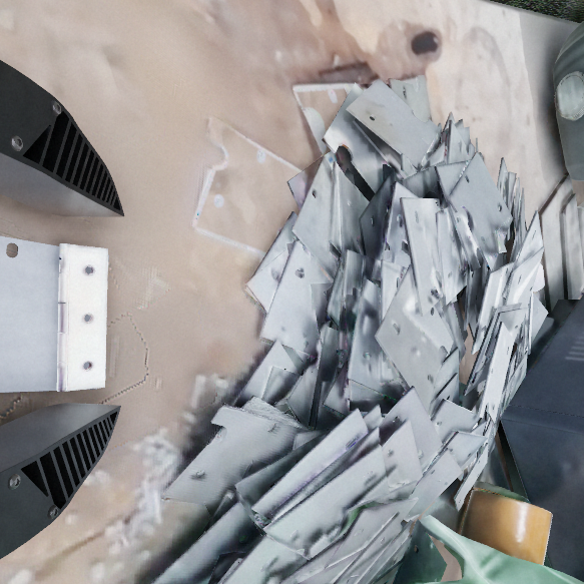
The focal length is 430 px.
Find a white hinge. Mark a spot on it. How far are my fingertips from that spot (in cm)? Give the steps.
Where the fingertips would meet: pixel (105, 310), depth ≈ 17.8 cm
White hinge: pixel (72, 327), depth ≈ 16.9 cm
Ahead = object depth - fingertip depth = 16.9 - 17.8 = -0.9 cm
Right of the fingertips ≈ -1.0 cm
Down from the fingertips ≈ 0.7 cm
Distance = √(ahead² + right² + down²) = √((-0.9)² + (-1.0)² + 0.7²) = 1.5 cm
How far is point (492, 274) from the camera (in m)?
0.276
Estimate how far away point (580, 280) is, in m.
0.655
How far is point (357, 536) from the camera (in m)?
0.224
